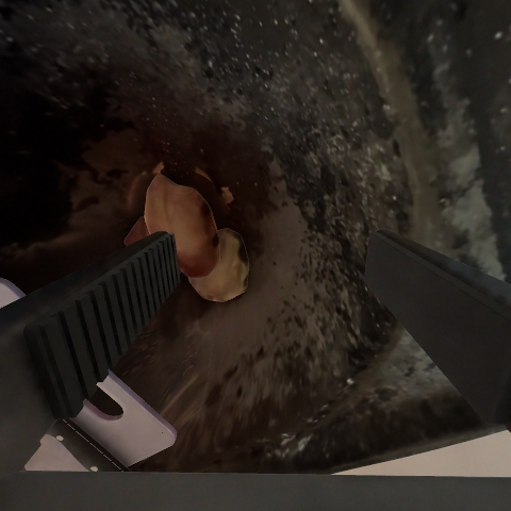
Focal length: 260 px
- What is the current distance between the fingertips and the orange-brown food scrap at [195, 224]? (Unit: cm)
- 21.3 cm, roughly.
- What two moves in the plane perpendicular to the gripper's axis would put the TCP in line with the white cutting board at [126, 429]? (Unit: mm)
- It's 128 mm to the left and 190 mm down.
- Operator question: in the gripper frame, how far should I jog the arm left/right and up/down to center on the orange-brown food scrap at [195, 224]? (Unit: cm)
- To line the gripper up with the orange-brown food scrap at [195, 224] in its own frame, it should move 8.8 cm to the left and 3.0 cm down.
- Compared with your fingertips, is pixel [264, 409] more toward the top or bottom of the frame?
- Pixel [264, 409] is closer to the bottom edge than the fingertips.
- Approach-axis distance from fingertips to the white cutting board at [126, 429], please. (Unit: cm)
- 5.7 cm more.
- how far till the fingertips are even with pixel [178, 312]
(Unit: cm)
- Estimated 21.1 cm.
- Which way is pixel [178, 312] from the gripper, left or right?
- Left for pixel [178, 312].
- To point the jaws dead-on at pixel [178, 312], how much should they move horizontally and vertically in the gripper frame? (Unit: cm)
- To center pixel [178, 312] on the tool axis, the gripper moves 12.9 cm to the left and 16.3 cm down.
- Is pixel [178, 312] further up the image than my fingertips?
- No.
